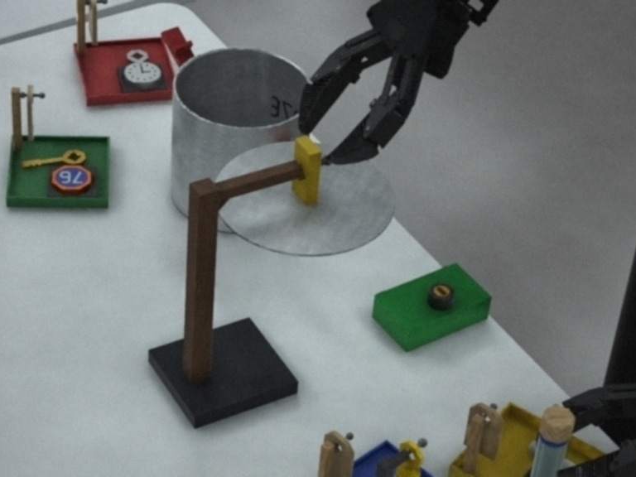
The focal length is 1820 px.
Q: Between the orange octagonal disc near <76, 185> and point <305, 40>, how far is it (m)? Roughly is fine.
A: 1.7
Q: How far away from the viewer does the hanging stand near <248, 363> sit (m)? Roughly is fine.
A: 1.9
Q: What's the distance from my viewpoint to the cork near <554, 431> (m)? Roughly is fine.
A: 1.7
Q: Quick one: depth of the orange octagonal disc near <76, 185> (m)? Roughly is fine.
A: 2.1
